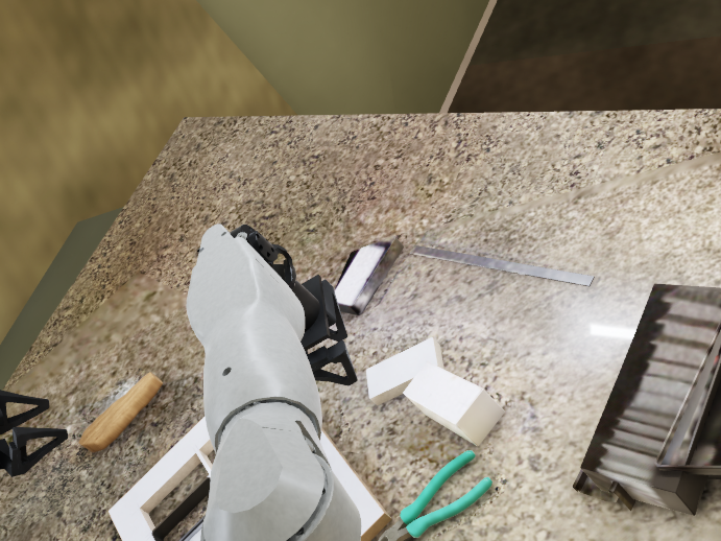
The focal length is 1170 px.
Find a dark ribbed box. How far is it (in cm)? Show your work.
Pixel: (671, 358)
Opposite edges: (636, 500), (695, 286)
Size in the image = √((695 - 636)² + (500 - 286)²) = 222 px
True size ≈ 23.8 cm
Depth = focal length × true size / size in the image = 1170 × 23.8 / 222 = 125.4 cm
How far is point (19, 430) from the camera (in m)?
1.587
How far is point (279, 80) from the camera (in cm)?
293.3
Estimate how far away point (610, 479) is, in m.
1.201
